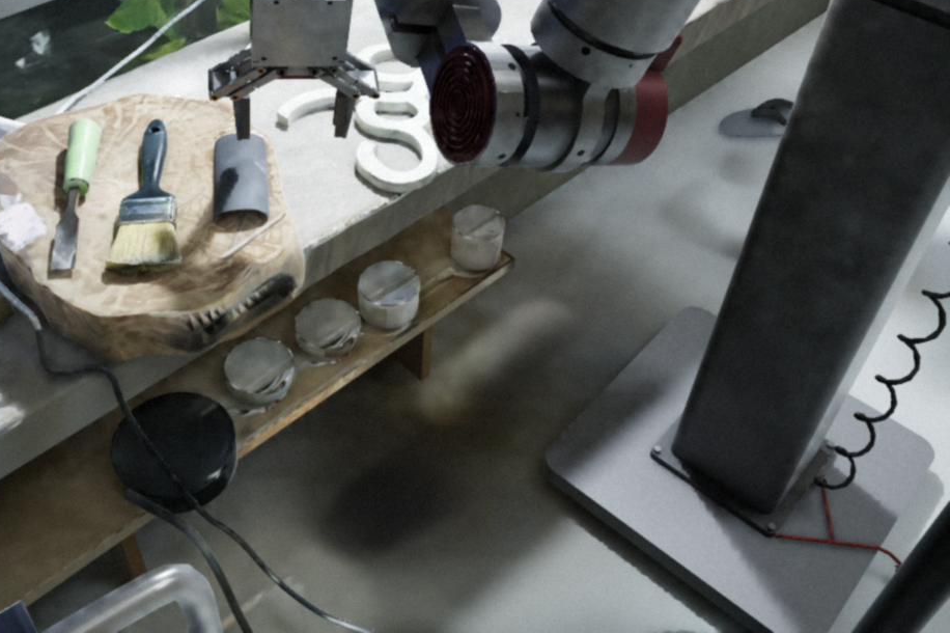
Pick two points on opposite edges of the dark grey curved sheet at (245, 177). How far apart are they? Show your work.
Real size ≈ 5.2 cm
Opposite edges: (213, 177), (267, 177)
Size in the image = 267 - 213 = 54 px
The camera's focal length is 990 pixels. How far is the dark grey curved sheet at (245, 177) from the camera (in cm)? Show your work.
Depth = focal length · real size / size in the image = 990 · 5.2 / 54 = 95.3 cm
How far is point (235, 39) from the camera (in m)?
1.28
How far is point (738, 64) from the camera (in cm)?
221.7
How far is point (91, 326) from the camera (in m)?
0.86
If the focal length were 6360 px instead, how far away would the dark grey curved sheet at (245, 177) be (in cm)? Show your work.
Depth = focal length · real size / size in the image = 6360 · 5.2 / 54 = 612.4 cm
